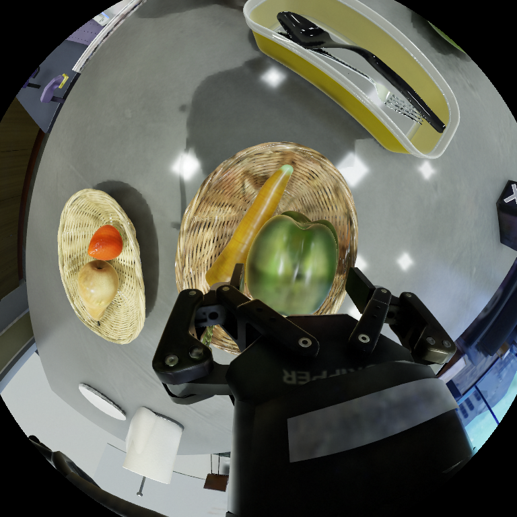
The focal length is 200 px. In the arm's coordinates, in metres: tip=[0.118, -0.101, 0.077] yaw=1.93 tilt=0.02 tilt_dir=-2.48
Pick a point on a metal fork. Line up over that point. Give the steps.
Metal fork: pixel (384, 92)
Where the gripper would land: (289, 251)
Gap right in the picture ≈ 0.110 m
Gap up in the picture ≈ 0.204 m
Picture right, in the arm's axes = (cos(yaw), sin(yaw)) = (cos(1.93), sin(1.93)) = (-0.352, 0.936)
Picture up, in the arm's axes = (-sin(yaw), cos(yaw)) = (-0.936, -0.352)
Move = gap right × picture right + gap up × picture up = 0.110 × (-0.352, 0.936) + 0.204 × (-0.936, -0.352) = (-0.230, 0.031) m
Goal = tip + move = (0.118, -0.101) + (-0.230, 0.031) = (-0.112, -0.070) m
Distance to move = √((-0.230)² + 0.031²) = 0.232 m
Lined up before the move (within 0.02 m)? 0.232 ≥ 0.02, so no
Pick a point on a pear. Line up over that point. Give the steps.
Pear: pixel (99, 283)
Where the gripper would land: (289, 251)
Gap right in the picture ≈ -0.229 m
Gap up in the picture ≈ -0.039 m
Picture right, in the arm's axes = (cos(yaw), sin(yaw)) = (cos(1.93), sin(1.93)) = (-0.352, 0.936)
Picture up, in the arm's axes = (-sin(yaw), cos(yaw)) = (-0.936, -0.352)
Move = gap right × picture right + gap up × picture up = -0.229 × (-0.352, 0.936) + (-0.039) × (-0.936, -0.352) = (0.117, -0.201) m
Goal = tip + move = (0.118, -0.101) + (0.117, -0.201) = (0.235, -0.302) m
Distance to move = √(0.117² + (-0.201)²) = 0.233 m
Lined up before the move (within 0.02 m)? 0.233 ≥ 0.02, so no
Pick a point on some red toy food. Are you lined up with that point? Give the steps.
Red toy food: pixel (103, 250)
Where the gripper would land: (289, 251)
Gap right in the picture ≈ -0.218 m
Gap up in the picture ≈ 0.002 m
Picture right, in the arm's axes = (cos(yaw), sin(yaw)) = (cos(1.93), sin(1.93)) = (-0.352, 0.936)
Picture up, in the arm's axes = (-sin(yaw), cos(yaw)) = (-0.936, -0.352)
Move = gap right × picture right + gap up × picture up = -0.218 × (-0.352, 0.936) + 0.002 × (-0.936, -0.352) = (0.075, -0.205) m
Goal = tip + move = (0.118, -0.101) + (0.075, -0.205) = (0.193, -0.306) m
Distance to move = √(0.075² + (-0.205)²) = 0.218 m
Lined up (within 0.02 m)? 0.218 ≥ 0.02, so no
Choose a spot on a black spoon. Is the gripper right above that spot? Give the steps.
Black spoon: pixel (303, 38)
Where the gripper would land: (289, 251)
Gap right in the picture ≈ 0.009 m
Gap up in the picture ≈ 0.261 m
Picture right, in the arm's axes = (cos(yaw), sin(yaw)) = (cos(1.93), sin(1.93)) = (-0.352, 0.936)
Picture up, in the arm's axes = (-sin(yaw), cos(yaw)) = (-0.936, -0.352)
Move = gap right × picture right + gap up × picture up = 0.009 × (-0.352, 0.936) + 0.261 × (-0.936, -0.352) = (-0.247, -0.083) m
Goal = tip + move = (0.118, -0.101) + (-0.247, -0.083) = (-0.129, -0.184) m
Distance to move = √((-0.247)² + (-0.083)²) = 0.261 m
Lined up (within 0.02 m)? 0.261 ≥ 0.02, so no
